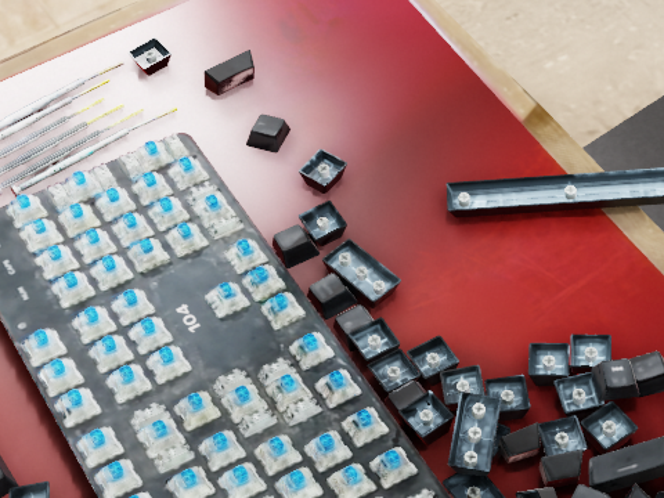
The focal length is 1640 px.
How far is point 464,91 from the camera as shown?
0.846m

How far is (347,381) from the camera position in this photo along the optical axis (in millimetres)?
716

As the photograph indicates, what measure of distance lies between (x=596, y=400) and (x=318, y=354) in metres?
0.124

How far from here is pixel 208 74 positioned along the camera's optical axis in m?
0.852

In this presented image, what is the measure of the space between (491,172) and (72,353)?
0.224 metres

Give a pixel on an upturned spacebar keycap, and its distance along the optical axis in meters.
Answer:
(580, 197), 0.787 meters

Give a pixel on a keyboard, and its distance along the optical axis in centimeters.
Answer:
(230, 353), 73.7 centimeters

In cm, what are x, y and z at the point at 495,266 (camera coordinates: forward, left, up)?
(77.3, -7.7, -0.8)

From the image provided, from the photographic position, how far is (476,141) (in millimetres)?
824

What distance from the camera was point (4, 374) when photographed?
2.512 ft

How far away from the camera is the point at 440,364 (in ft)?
2.414

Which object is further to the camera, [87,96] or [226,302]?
[87,96]

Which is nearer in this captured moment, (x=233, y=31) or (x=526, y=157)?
(x=526, y=157)

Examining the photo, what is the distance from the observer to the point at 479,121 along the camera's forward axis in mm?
832

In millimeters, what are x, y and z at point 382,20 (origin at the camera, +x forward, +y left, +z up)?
(887, -27, 124)

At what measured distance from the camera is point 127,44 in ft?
2.943

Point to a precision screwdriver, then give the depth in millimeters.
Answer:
[50,97], 871 millimeters

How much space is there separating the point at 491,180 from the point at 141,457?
0.719 feet

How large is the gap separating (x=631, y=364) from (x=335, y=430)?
5.26 inches

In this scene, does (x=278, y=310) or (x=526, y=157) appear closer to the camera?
(x=278, y=310)
